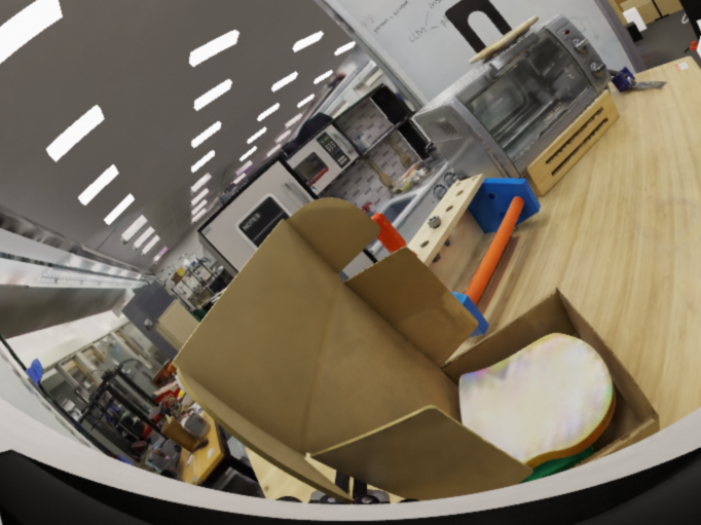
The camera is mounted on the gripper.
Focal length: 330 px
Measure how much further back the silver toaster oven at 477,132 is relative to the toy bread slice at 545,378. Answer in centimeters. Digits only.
25.6

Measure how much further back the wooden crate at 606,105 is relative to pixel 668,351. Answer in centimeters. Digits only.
28.3

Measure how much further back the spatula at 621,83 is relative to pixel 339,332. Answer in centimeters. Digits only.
28.5

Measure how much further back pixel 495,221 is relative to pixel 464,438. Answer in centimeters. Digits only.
39.6

